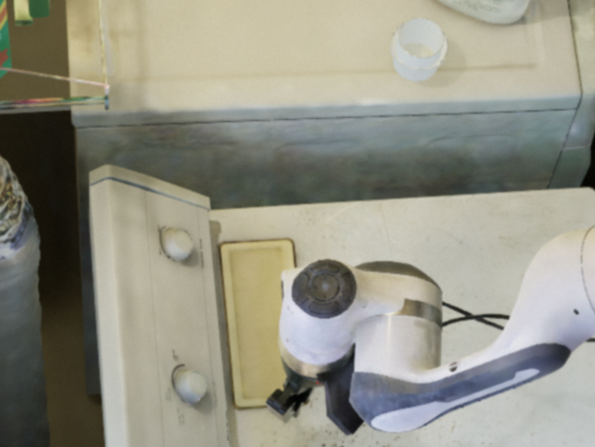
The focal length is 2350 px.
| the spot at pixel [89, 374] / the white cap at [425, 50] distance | 1.01 metres |
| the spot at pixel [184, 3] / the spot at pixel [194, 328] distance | 0.45 metres |
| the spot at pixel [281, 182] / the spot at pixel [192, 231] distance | 0.30 metres |
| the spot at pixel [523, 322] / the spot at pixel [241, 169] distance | 0.74 metres |
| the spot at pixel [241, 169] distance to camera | 3.12 metres |
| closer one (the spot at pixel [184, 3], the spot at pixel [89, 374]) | the spot at pixel [184, 3] |
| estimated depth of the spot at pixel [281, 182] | 3.17 metres |
